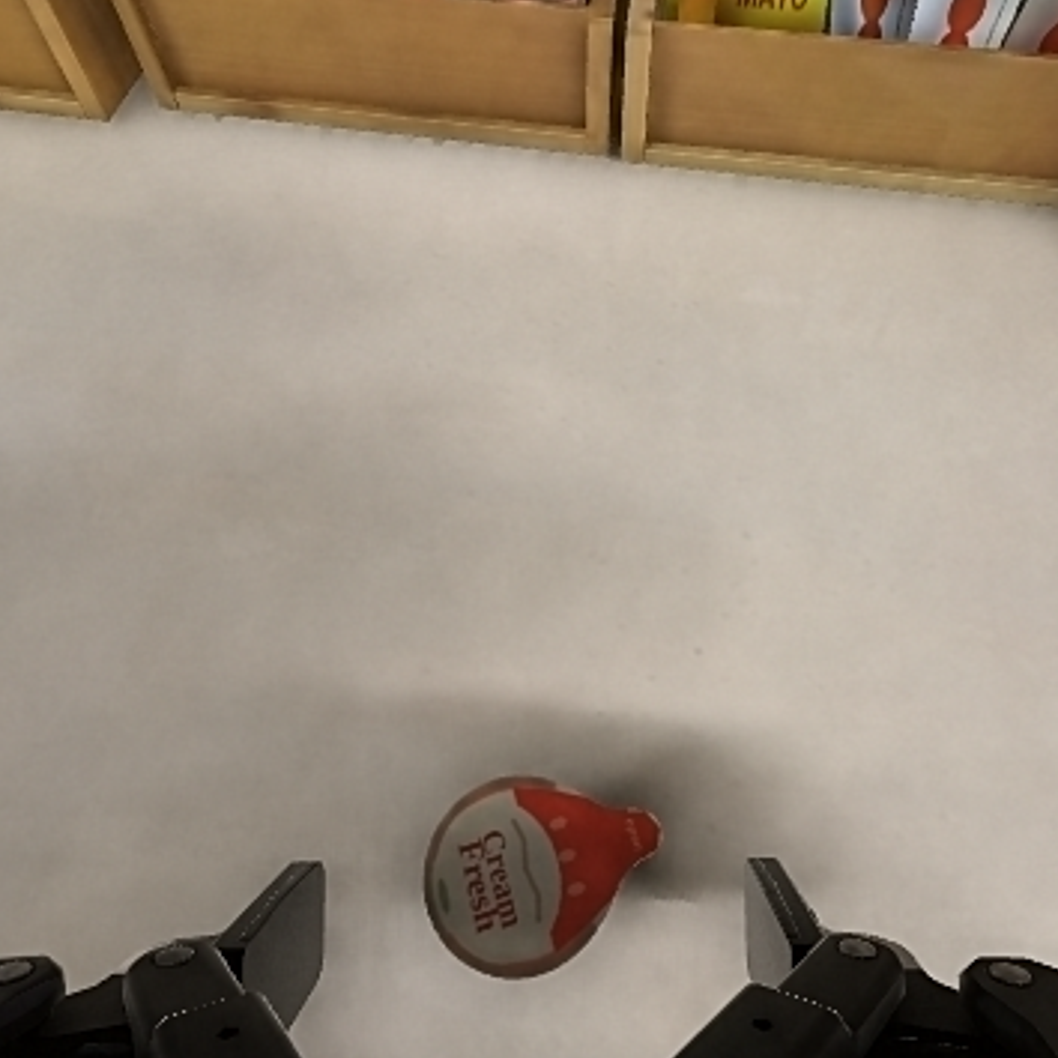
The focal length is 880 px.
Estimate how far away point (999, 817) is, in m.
0.20
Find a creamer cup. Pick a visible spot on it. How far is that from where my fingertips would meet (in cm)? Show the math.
Where the fingertips would meet: at (536, 889), depth ≈ 17.2 cm
Creamer cup: at (524, 886), depth ≈ 16.3 cm
Forward = object depth − fingertip depth = 16.3 − 17.2 = -0.9 cm
Right of the fingertips ≈ -0.2 cm
Down from the fingertips ≈ -0.5 cm
Straight-line distance = √(forward² + right² + down²) = √((-0.9)² + (-0.2)² + (-0.5)²) = 1.0 cm
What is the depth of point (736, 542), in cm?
23.3
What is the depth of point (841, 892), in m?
0.19
